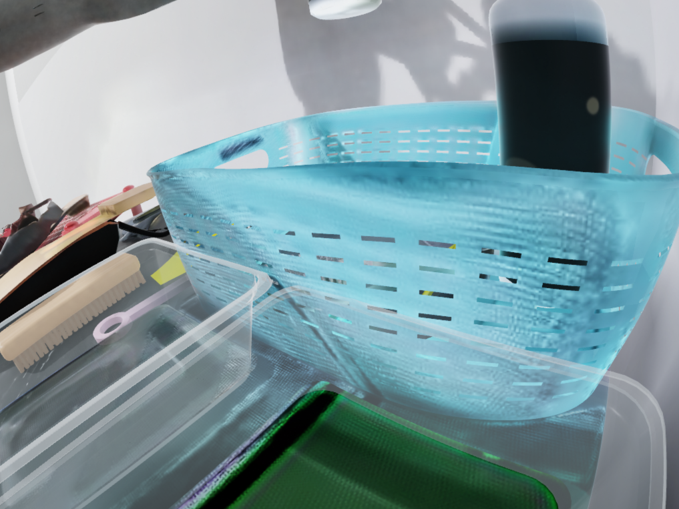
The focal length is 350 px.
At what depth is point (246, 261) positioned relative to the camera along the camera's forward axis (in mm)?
138

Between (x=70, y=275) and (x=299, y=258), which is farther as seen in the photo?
(x=70, y=275)

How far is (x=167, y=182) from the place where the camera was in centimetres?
15.2

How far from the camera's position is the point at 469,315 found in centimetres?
9.0

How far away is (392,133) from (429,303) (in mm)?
208

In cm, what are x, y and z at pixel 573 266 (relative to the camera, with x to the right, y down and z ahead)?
(5.3, 0.3, 6.7)

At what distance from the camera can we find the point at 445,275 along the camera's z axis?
0.291ft

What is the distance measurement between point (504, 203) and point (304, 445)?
91 mm

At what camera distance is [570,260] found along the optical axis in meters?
0.126

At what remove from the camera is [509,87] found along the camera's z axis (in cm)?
11.4

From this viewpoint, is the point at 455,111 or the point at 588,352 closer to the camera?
the point at 588,352

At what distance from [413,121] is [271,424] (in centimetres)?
23.4

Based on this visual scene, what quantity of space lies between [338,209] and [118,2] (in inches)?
14.78

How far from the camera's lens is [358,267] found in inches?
4.00

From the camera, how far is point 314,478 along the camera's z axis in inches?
3.46

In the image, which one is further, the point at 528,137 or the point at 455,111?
the point at 455,111

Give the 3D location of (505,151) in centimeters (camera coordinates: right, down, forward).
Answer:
(6.9, -4.4, 13.1)
